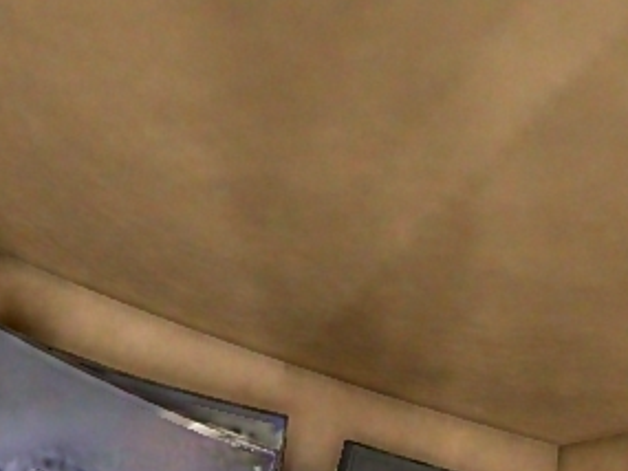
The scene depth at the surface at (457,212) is 19.6 centimetres.
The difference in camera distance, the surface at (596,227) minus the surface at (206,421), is -13.5 centimetres.
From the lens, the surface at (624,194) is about 15.8 centimetres away.
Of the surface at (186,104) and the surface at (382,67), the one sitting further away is the surface at (186,104).
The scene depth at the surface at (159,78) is 17.9 centimetres.
